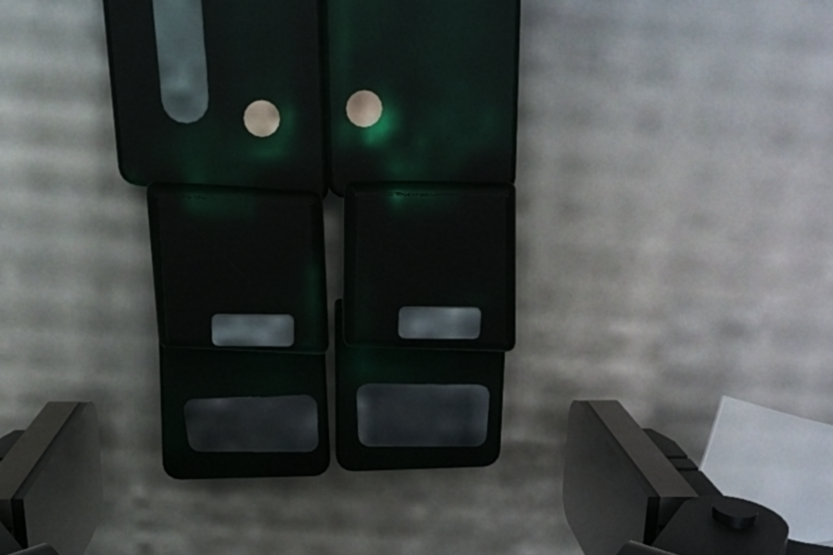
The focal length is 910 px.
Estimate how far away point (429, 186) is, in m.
0.14
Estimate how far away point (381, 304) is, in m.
0.14
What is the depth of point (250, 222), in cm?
13.9
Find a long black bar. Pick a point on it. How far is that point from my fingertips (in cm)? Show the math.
Where the fingertips would meet: pixel (332, 443), depth ≈ 15.7 cm
Long black bar: pixel (443, 163), depth ≈ 13.9 cm
Forward = object depth - fingertip depth = 13.9 - 15.7 = -1.8 cm
Right of the fingertips ≈ 1.7 cm
Down from the fingertips ≈ -4.6 cm
Distance = √(forward² + right² + down²) = √((-1.8)² + 1.7² + (-4.6)²) = 5.2 cm
